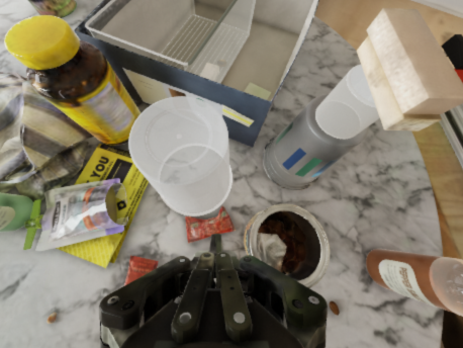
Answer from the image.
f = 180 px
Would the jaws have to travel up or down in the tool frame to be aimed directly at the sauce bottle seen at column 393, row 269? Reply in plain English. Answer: In gripper coordinates, pointing straight at the sauce bottle seen at column 393, row 269 requires the gripper to move down.
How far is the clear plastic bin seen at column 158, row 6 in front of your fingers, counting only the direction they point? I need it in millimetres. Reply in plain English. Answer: Measured along the approach axis, the fingertips are short of the clear plastic bin seen at column 158, row 6 by 149 mm.
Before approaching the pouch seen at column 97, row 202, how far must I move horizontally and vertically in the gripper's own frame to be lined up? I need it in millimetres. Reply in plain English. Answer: To line the gripper up with the pouch seen at column 97, row 202 in its own frame, it should move 148 mm to the left and 30 mm up.
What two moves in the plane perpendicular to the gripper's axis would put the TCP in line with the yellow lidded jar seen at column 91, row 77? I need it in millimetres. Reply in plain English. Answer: To center the yellow lidded jar seen at column 91, row 77 on the tool axis, the gripper moves 132 mm to the left and 171 mm up.
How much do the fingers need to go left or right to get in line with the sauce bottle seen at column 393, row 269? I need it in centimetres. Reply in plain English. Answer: The left/right gap between the gripper fingers and the sauce bottle seen at column 393, row 269 measures 19.9 cm to the right.
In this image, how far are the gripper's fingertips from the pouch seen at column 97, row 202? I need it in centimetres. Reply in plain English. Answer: The distance separating the pouch seen at column 97, row 202 from the fingertips is 15.6 cm.
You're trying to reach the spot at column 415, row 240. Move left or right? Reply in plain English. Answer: Measured against the claw, the spot at column 415, row 240 lies right.
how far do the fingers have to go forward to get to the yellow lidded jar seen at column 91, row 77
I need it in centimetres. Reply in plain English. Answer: Counting only the direction the gripper points, the yellow lidded jar seen at column 91, row 77 is ahead of the jaw tips by 1.4 cm.
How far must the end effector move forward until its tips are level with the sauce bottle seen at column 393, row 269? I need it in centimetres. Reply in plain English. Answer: In the pointing direction, the distance still to close between the jaws and the sauce bottle seen at column 393, row 269 is 1.8 cm.
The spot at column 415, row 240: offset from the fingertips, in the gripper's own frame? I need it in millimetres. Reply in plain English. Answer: The hand-frame displacement from the fingertips to the spot at column 415, row 240 is 281 mm to the right, 33 mm down and 72 mm forward.
